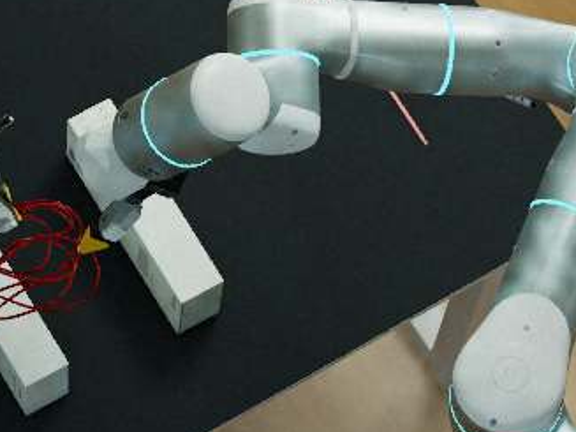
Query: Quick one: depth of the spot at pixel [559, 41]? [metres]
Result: 3.97
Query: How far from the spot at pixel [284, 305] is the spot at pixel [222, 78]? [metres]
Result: 0.73
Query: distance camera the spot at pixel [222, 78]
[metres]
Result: 3.74
